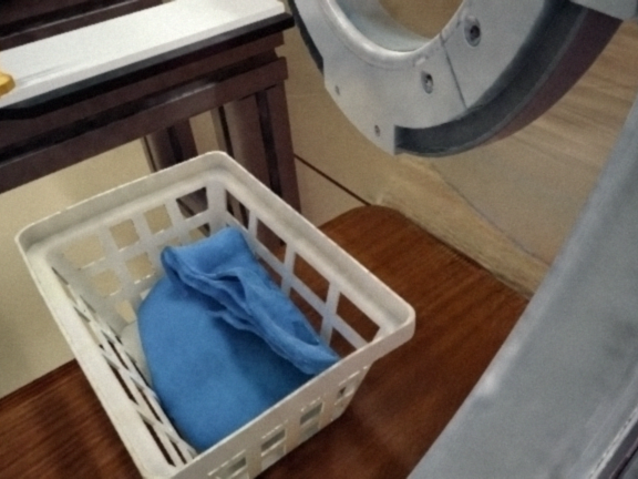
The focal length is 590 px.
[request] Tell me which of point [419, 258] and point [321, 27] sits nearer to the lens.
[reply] Point [321, 27]
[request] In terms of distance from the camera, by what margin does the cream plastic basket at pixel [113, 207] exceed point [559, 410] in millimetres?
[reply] 171 millimeters
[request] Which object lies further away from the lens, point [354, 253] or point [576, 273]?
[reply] Point [354, 253]
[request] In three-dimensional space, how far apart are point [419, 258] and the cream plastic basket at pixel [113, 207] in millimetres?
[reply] 158 millimeters
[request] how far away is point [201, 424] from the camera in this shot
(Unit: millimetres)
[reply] 240 millimeters
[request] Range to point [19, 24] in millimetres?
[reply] 444 millimeters
